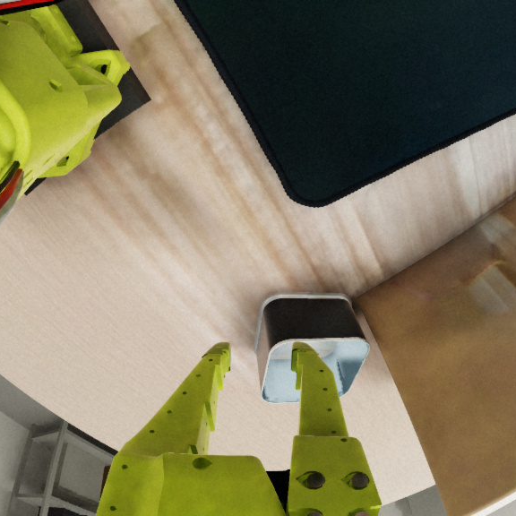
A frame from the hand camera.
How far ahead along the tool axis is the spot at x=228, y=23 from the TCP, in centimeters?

4.3 cm

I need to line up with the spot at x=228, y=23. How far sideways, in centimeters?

1.4 cm to the left

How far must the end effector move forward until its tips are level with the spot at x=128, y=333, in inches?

2.7 in

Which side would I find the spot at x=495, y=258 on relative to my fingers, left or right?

right

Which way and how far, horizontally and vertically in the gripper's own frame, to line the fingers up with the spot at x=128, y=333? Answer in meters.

0.092 m to the left, 0.048 m down

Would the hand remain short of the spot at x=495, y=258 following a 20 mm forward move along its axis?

yes

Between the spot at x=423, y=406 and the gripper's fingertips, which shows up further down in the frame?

the spot at x=423, y=406

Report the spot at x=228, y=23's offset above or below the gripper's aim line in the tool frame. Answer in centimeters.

13.6 cm up

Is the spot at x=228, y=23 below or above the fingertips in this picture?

above

